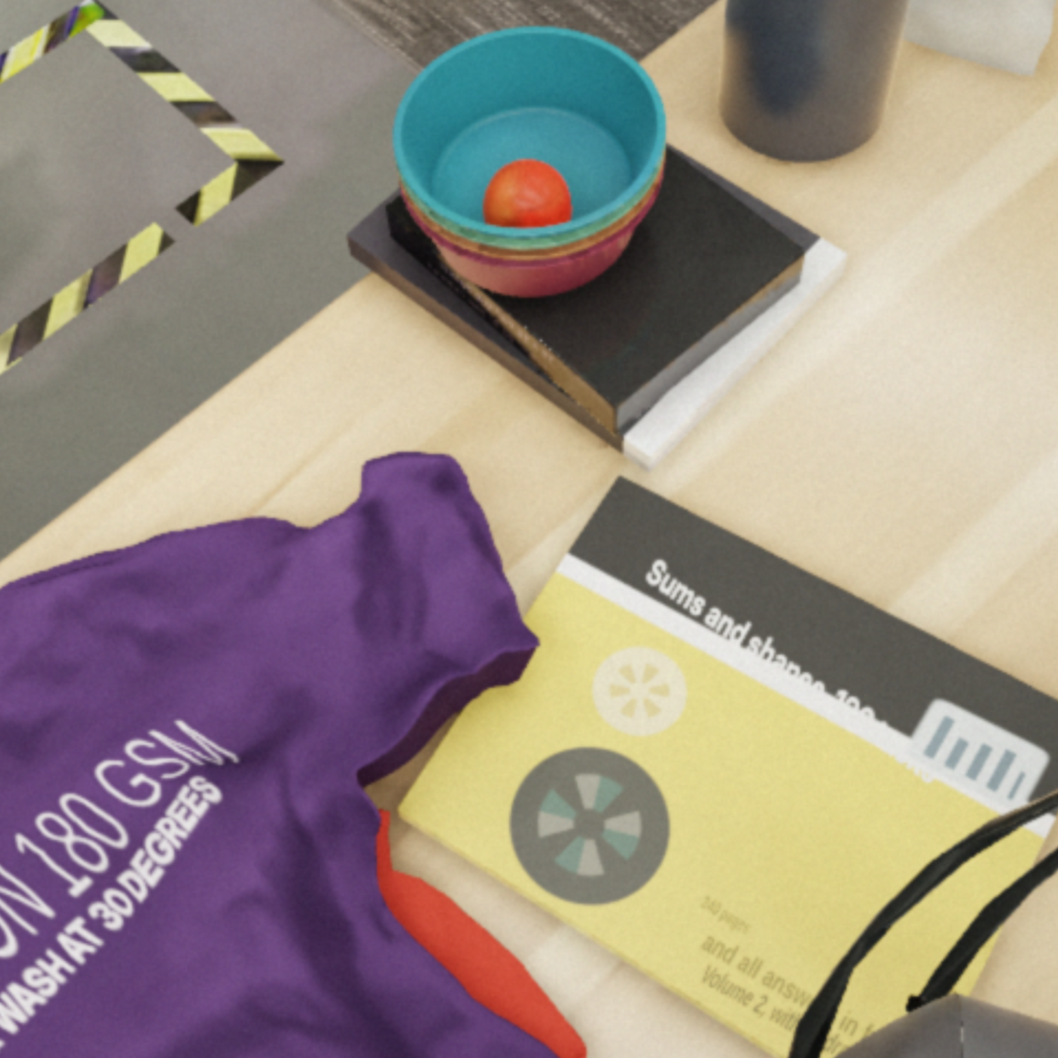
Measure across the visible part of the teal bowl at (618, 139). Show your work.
Actual span ≈ 12.3 cm
Opposite edges: (392, 133), (665, 133)
Apparent span = 665 - 392 = 273 px
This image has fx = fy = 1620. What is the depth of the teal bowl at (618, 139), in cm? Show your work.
Distance = focal length × actual span / apparent span = 1620 × 12.3 / 273 = 73.0 cm
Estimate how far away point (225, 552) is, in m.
0.74
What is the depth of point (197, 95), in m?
2.33
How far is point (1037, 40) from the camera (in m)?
0.84
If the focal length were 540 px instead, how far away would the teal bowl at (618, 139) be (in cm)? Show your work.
Distance = focal length × actual span / apparent span = 540 × 12.3 / 273 = 24.3 cm
